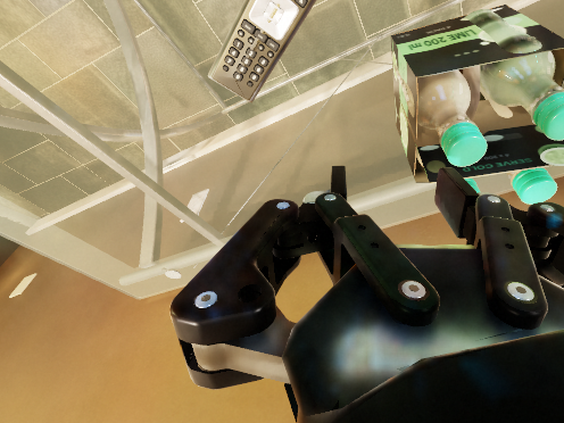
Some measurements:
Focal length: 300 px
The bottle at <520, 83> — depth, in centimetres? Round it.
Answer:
17 centimetres.
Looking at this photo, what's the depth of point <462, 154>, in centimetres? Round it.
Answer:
17 centimetres.
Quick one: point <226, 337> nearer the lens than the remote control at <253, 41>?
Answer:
Yep.
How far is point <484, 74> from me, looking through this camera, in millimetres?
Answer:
196 millimetres.
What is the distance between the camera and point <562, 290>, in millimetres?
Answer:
66 millimetres.
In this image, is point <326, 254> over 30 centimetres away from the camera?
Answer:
Nope.
